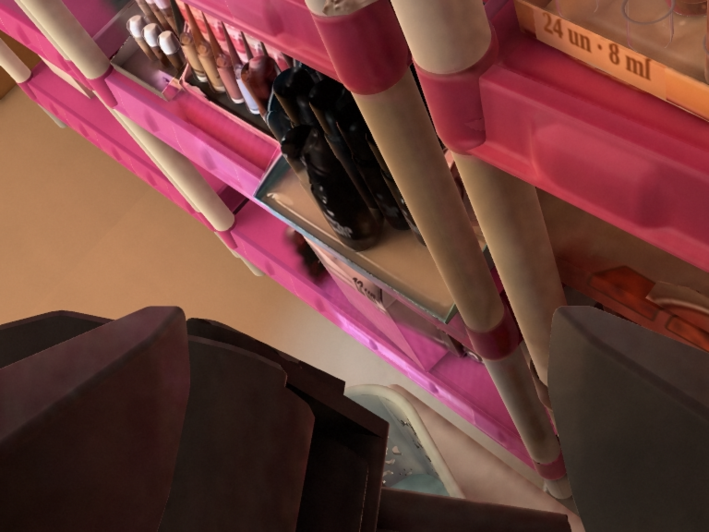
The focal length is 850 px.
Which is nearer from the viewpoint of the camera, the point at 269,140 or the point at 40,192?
the point at 269,140

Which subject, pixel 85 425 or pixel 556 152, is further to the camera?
pixel 556 152

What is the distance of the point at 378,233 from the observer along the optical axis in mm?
684

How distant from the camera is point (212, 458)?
166 mm

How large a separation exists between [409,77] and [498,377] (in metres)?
0.339

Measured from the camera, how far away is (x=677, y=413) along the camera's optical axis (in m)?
0.065

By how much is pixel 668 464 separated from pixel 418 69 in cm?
27.6

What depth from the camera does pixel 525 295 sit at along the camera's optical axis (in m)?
0.458

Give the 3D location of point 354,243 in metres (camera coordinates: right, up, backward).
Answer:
(0.000, 0.018, -0.674)

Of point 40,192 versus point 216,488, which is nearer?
point 216,488

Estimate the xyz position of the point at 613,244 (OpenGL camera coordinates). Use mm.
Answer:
(142, 12, -465)

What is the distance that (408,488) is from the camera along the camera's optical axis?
0.501 meters

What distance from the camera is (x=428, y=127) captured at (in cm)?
44.4

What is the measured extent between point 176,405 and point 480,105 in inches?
10.41

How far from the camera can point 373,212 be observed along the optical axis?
0.701 meters

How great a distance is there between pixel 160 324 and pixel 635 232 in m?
0.256

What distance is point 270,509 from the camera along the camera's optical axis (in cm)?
17.2
